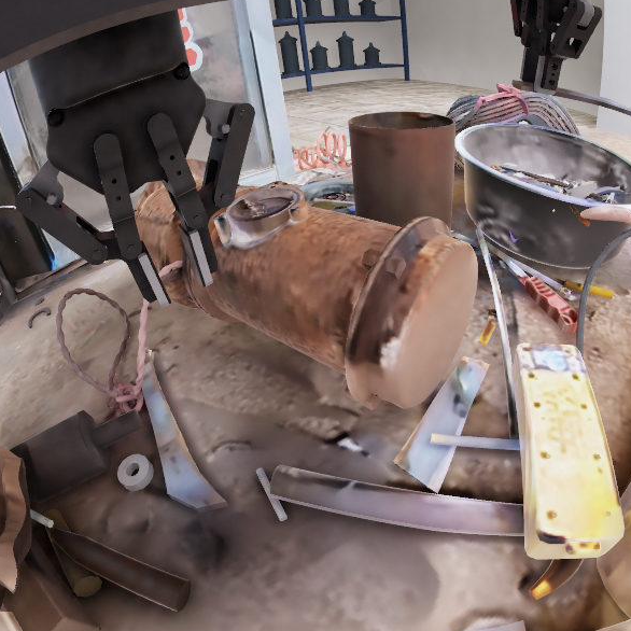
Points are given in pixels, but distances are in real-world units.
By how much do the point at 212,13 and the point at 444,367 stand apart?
2.910ft

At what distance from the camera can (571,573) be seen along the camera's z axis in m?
0.169

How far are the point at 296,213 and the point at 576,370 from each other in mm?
265

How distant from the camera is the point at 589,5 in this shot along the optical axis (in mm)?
168

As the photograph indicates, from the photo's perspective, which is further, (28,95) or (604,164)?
(28,95)

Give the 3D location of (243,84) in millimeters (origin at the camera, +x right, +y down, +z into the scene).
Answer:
(-173, -558, 803)

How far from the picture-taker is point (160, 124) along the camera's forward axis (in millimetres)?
156

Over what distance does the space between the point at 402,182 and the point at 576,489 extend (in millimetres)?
343

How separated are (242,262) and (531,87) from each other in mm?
315

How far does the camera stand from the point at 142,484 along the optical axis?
0.938 ft

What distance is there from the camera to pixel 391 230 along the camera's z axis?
0.278m

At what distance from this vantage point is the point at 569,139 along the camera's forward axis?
1.782ft

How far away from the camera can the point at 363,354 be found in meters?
0.247

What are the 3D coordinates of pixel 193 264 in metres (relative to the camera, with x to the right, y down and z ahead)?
(-0.074, -0.032, 0.223)

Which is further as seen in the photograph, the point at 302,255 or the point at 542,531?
the point at 302,255

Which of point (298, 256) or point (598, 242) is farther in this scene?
point (598, 242)

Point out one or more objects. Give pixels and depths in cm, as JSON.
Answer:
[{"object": "yellow power strip", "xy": [548, 434], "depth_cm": 22.1}]

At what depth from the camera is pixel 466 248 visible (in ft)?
0.856
